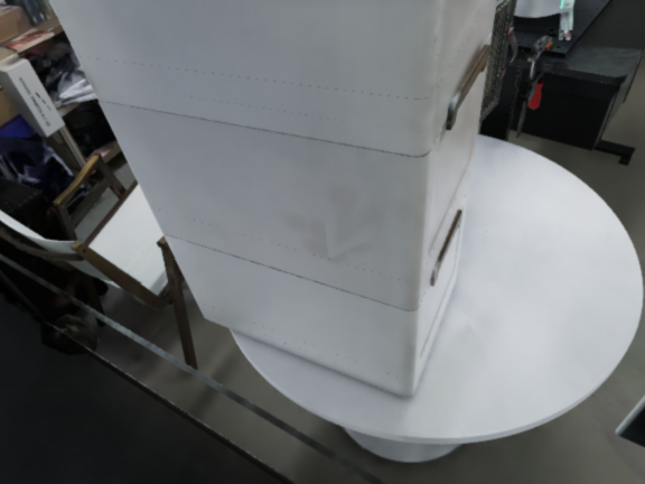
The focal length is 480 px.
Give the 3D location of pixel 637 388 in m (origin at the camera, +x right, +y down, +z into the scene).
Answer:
(0.998, 0.464, 1.595)

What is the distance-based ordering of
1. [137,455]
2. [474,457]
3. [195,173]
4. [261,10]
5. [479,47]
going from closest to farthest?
[261,10] < [479,47] < [195,173] < [474,457] < [137,455]

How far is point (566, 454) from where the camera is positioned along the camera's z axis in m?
1.480

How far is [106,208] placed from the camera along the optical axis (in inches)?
98.89

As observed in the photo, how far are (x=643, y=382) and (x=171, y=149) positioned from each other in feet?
5.444

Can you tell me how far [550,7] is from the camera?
1.241 meters

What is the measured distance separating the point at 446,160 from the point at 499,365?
1.563ft

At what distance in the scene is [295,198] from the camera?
0.613m

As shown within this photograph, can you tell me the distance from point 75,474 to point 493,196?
5.169 ft

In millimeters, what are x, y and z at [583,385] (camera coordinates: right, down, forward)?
(450, 249, 862)

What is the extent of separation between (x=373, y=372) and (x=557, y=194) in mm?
670

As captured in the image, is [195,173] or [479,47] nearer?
[479,47]

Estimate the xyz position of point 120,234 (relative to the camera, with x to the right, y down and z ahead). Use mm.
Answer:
(-768, -28, 1784)

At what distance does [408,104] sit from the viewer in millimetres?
448

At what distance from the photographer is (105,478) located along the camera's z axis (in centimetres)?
155.0

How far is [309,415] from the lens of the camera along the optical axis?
1634 millimetres

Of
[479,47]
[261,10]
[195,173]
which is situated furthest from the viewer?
[195,173]

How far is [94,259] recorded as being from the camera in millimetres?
1250

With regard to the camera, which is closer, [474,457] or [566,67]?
[566,67]

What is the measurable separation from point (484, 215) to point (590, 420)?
2.770 feet

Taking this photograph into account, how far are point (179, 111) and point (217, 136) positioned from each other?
0.186 ft

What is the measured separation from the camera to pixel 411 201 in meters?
0.530

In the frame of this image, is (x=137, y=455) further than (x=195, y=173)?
Yes
